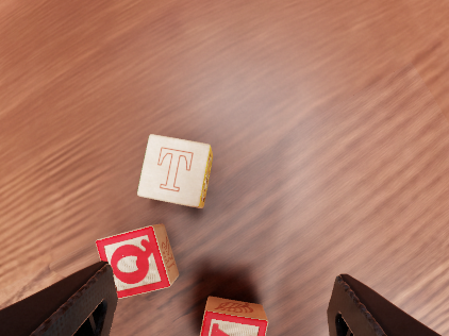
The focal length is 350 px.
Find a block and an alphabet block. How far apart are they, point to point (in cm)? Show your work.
Block: at (181, 175), depth ≈ 15.8 cm
Alphabet block: at (156, 269), depth ≈ 15.1 cm
Difference in the image plane ≈ 4.4 cm
Depth difference = 15.8 − 15.1 = 0.7 cm
Total distance = √(difference in the image plane² + depth difference²) = √(4.4² + 0.7²) = 4.5 cm
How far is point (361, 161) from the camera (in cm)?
19.0
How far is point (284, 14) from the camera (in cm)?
20.7
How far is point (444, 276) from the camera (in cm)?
17.6
